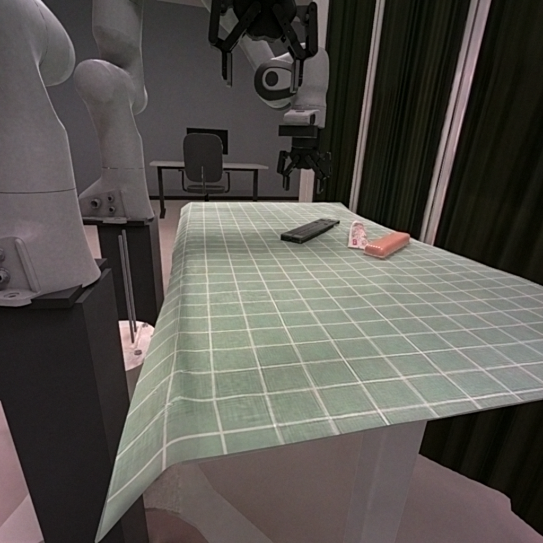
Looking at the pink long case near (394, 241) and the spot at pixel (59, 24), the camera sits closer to the spot at pixel (59, 24).
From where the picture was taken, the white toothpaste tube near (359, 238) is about 809 mm away.
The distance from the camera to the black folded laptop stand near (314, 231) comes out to 859 mm.
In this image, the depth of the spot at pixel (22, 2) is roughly 361 mm.
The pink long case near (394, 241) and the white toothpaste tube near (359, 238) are 83 mm apart.
